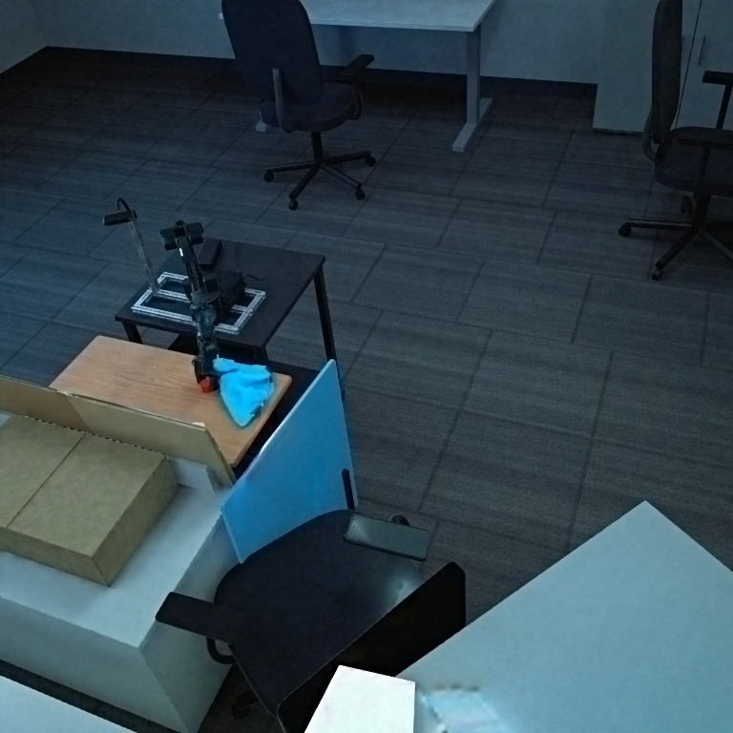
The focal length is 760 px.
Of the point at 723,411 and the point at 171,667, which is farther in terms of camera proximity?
the point at 723,411

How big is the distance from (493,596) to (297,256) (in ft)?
4.168

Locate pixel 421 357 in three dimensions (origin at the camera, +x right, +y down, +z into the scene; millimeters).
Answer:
(229, -38, 3171)

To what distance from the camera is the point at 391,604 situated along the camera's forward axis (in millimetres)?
1877

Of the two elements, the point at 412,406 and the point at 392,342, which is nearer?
the point at 412,406

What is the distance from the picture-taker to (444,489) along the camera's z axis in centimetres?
266.7

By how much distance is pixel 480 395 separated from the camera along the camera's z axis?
2981 mm

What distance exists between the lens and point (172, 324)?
92.51 inches

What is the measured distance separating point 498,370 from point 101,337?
154.0 centimetres

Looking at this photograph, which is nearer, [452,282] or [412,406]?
[412,406]

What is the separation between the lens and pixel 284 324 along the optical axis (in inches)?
134.30

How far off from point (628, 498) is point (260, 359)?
1.323m

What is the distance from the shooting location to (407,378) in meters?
3.088

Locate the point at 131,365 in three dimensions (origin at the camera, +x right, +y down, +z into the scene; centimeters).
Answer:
(-69.1, -0.4, 223.3)

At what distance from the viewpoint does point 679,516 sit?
8.203ft

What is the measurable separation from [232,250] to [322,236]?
1.331 meters

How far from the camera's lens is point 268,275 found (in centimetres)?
249.6
